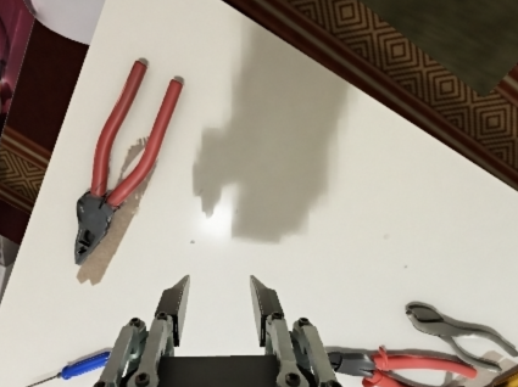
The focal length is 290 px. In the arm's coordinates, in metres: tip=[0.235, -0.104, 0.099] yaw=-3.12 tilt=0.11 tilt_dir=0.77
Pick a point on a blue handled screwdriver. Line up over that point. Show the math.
Blue handled screwdriver: at (67, 373)
Spot straight below the gripper: (225, 241)
Error right in the image ~ -0.179 m
Error up in the image ~ -0.164 m
Image right, in the arm's axes = (cos(yaw), sin(yaw)) = (cos(-3.12), sin(-3.12)) = (-1.000, -0.022)
Image up, in the arm's axes = (-sin(yaw), cos(yaw)) = (0.022, -1.000)
Move = error right * image right + error up * image up = -0.179 * (-1.000, -0.022) + (-0.164) * (0.022, -1.000) = (0.175, 0.168) m
Target = tip + move = (0.235, -0.104) + (0.175, 0.168) = (0.410, 0.064) m
Length of the move = sqrt(0.175**2 + 0.168**2) = 0.243 m
Lined up before moving (within 0.02 m)? 0.243 >= 0.02, so no
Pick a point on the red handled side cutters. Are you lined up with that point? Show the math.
Red handled side cutters: at (356, 362)
Spot straight below the gripper: (225, 241)
Error right in the image ~ 0.134 m
Error up in the image ~ -0.123 m
Image right, in the arm's axes = (cos(yaw), sin(yaw)) = (cos(-3.12), sin(-3.12)) = (-1.000, -0.022)
Image up, in the arm's axes = (-sin(yaw), cos(yaw)) = (0.022, -1.000)
Move = error right * image right + error up * image up = 0.134 * (-1.000, -0.022) + (-0.123) * (0.022, -1.000) = (-0.137, 0.120) m
Target = tip + move = (0.235, -0.104) + (-0.137, 0.120) = (0.098, 0.016) m
Length of the move = sqrt((-0.137)**2 + 0.120**2) = 0.182 m
Lined up (within 0.02 m)? 0.182 >= 0.02, so no
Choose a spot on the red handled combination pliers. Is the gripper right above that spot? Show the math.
Red handled combination pliers: at (92, 225)
Spot straight below the gripper: (225, 241)
Error right in the image ~ -0.122 m
Error up in the image ~ 0.018 m
Image right, in the arm's axes = (cos(yaw), sin(yaw)) = (cos(-3.12), sin(-3.12)) = (-1.000, -0.022)
Image up, in the arm's axes = (-sin(yaw), cos(yaw)) = (0.022, -1.000)
Move = error right * image right + error up * image up = -0.122 * (-1.000, -0.022) + 0.018 * (0.022, -1.000) = (0.122, -0.015) m
Target = tip + move = (0.235, -0.104) + (0.122, -0.015) = (0.357, -0.119) m
Length of the move = sqrt(0.122**2 + (-0.015)**2) = 0.123 m
Lined up (within 0.02 m)? 0.123 >= 0.02, so no
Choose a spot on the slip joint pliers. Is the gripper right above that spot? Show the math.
Slip joint pliers: at (439, 325)
Spot straight below the gripper: (225, 241)
Error right in the image ~ 0.204 m
Error up in the image ~ -0.074 m
Image right, in the arm's axes = (cos(yaw), sin(yaw)) = (cos(-3.12), sin(-3.12)) = (-1.000, -0.022)
Image up, in the arm's axes = (-sin(yaw), cos(yaw)) = (0.022, -1.000)
Move = error right * image right + error up * image up = 0.204 * (-1.000, -0.022) + (-0.074) * (0.022, -1.000) = (-0.206, 0.070) m
Target = tip + move = (0.235, -0.104) + (-0.206, 0.070) = (0.029, -0.034) m
Length of the move = sqrt((-0.206)**2 + 0.070**2) = 0.218 m
Lined up (within 0.02 m)? 0.218 >= 0.02, so no
